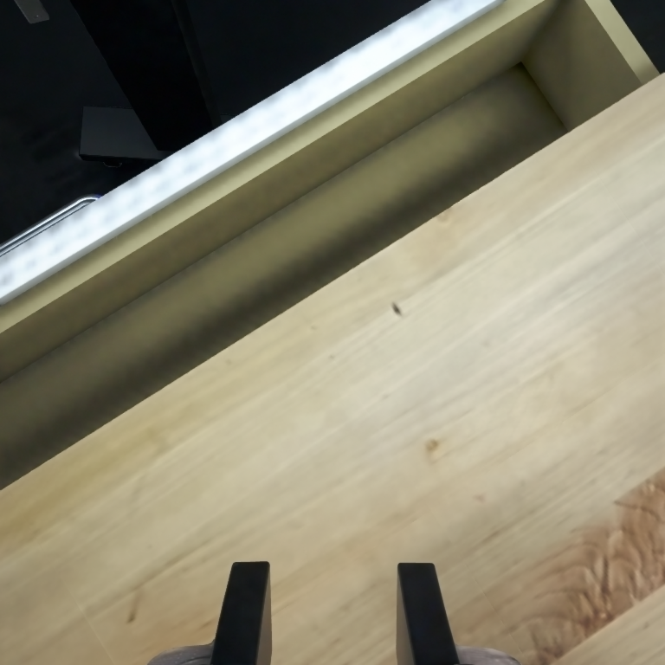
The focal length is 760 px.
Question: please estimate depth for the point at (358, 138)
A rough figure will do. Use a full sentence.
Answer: From where the picture was taken, the point at (358, 138) is about 46 centimeters away.

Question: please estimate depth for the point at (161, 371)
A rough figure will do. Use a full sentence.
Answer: From where the picture was taken, the point at (161, 371) is about 50 centimeters away.

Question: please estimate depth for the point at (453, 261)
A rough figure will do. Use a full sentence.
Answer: From where the picture was taken, the point at (453, 261) is about 35 centimeters away.

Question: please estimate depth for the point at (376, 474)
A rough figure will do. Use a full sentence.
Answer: From where the picture was taken, the point at (376, 474) is about 34 centimeters away.

